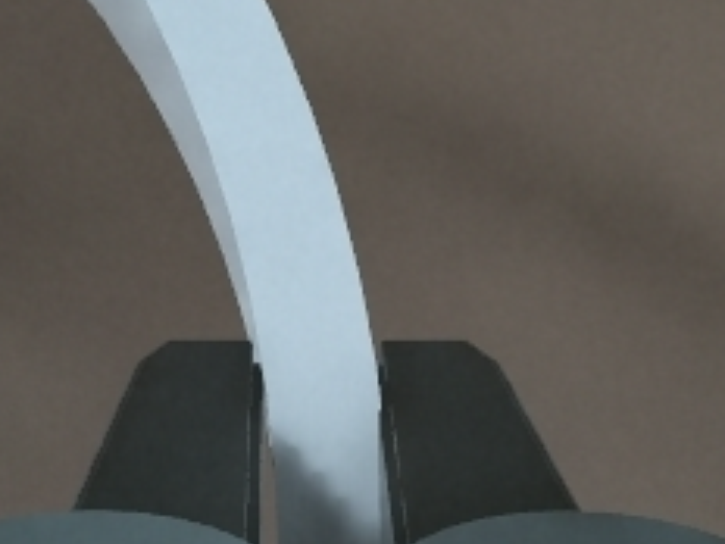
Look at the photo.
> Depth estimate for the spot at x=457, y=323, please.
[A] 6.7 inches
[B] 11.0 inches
B
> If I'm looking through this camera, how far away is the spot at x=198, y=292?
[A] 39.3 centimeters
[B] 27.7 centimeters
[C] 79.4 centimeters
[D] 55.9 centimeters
B
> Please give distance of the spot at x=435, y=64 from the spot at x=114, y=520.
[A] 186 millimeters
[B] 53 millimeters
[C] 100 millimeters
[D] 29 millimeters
A
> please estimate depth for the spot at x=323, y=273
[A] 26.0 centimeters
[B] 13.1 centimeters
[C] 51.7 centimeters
B
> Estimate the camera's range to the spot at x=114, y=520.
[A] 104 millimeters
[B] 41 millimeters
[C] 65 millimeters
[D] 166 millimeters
A
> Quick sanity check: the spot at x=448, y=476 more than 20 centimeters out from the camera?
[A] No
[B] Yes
A
